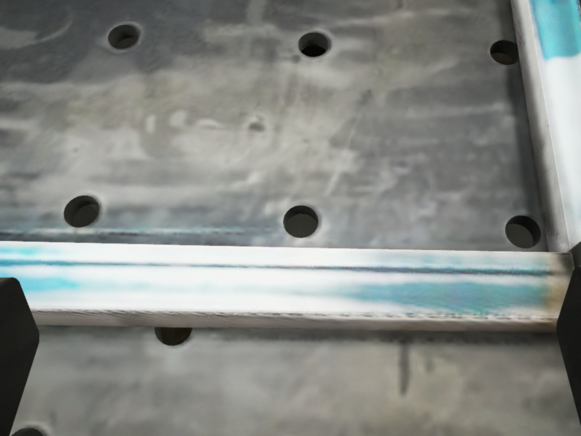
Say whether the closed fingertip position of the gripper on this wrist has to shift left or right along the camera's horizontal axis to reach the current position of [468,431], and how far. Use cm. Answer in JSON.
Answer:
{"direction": "right", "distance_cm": 6.9}

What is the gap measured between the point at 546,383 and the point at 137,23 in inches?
10.37

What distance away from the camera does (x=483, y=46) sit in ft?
0.918

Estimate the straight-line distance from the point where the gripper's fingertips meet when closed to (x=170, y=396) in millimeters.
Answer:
150

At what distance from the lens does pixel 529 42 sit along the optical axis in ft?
0.851

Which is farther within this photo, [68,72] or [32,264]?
[68,72]

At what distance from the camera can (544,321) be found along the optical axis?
0.663 ft

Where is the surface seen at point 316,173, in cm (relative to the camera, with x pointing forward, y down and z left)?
(25.6, -2.1, -1.2)

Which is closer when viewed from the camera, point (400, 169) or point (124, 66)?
point (400, 169)

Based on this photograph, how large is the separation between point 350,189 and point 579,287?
0.568ft

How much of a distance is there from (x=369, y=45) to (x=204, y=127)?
96mm

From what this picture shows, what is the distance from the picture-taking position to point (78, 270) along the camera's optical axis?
212mm

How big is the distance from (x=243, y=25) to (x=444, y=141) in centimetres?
12.3

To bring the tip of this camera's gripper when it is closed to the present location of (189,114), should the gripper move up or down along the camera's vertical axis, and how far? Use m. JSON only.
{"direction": "up", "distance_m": 0.065}

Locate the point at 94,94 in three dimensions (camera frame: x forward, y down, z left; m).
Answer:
(0.280, -0.062, 0.097)

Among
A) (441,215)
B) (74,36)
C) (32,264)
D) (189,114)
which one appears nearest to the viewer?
(32,264)

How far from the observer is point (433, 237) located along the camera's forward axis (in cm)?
24.1

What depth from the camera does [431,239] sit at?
0.241m

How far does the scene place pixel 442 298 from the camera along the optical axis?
202 mm

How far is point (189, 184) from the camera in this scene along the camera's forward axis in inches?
10.14

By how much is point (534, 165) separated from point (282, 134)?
4.75 inches

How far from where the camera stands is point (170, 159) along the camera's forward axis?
0.864 ft

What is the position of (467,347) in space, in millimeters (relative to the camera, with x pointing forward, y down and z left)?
(222, 53, -73)

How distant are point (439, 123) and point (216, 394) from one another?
6.33 inches

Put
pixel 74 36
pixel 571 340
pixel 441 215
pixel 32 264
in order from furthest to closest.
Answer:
pixel 74 36 > pixel 441 215 > pixel 32 264 > pixel 571 340

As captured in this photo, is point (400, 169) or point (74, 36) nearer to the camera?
point (400, 169)

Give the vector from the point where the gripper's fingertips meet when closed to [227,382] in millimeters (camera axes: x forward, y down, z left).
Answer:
(131, 52, 26)
